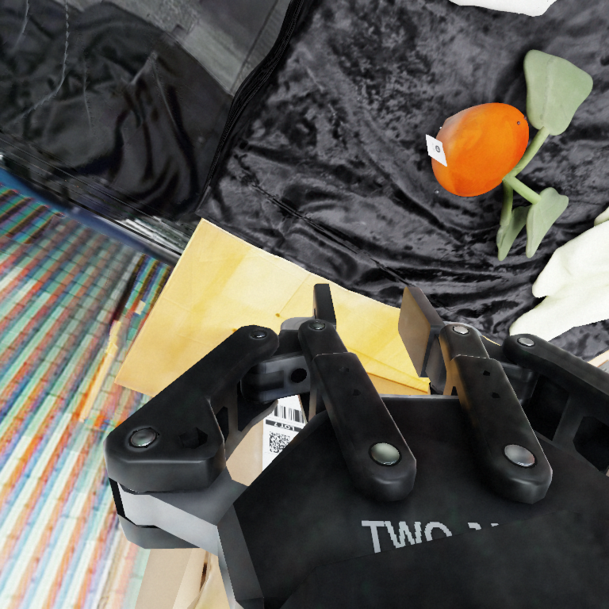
depth of the orange plushie at pixel 473,160 (centimetres) = 33
depth of pixel 545,46 (centimetres) = 35
depth of pixel 377,423 (centimetres) = 8
